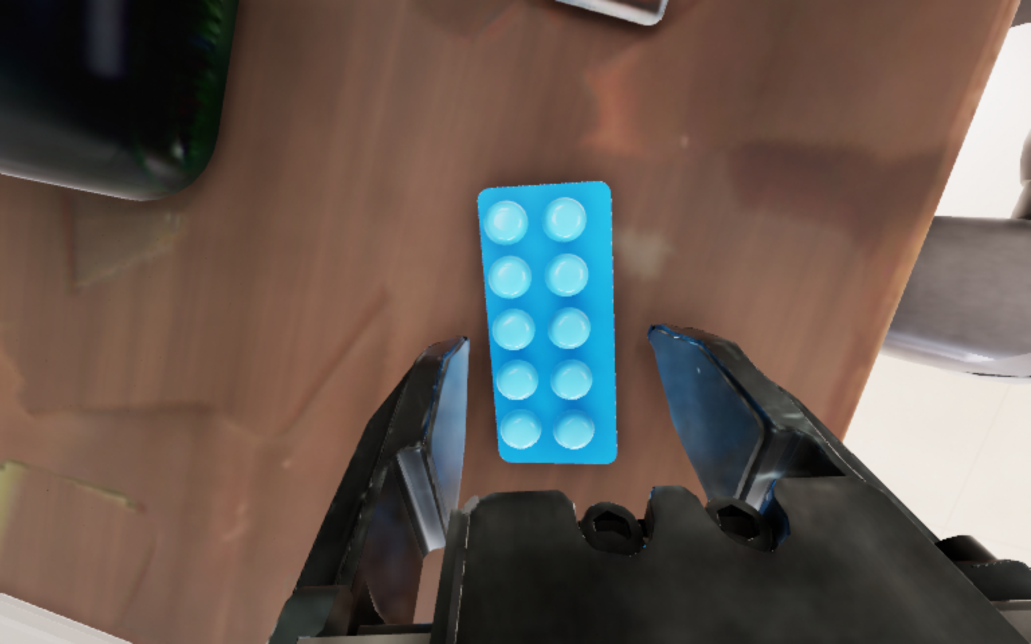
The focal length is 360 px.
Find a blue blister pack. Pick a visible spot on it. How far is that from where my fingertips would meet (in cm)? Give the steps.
Where the fingertips would meet: at (557, 335), depth ≈ 11.0 cm
Blue blister pack: at (561, 350), depth ≈ 11.8 cm
Forward = object depth - fingertip depth = 11.8 - 11.0 = 0.8 cm
Right of the fingertips ≈ 0.2 cm
Down from the fingertips ≈ 0.5 cm
Straight-line distance = √(forward² + right² + down²) = √(0.8² + 0.2² + 0.5²) = 1.0 cm
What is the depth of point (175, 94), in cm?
9.7
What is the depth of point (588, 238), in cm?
11.4
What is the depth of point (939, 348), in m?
0.219
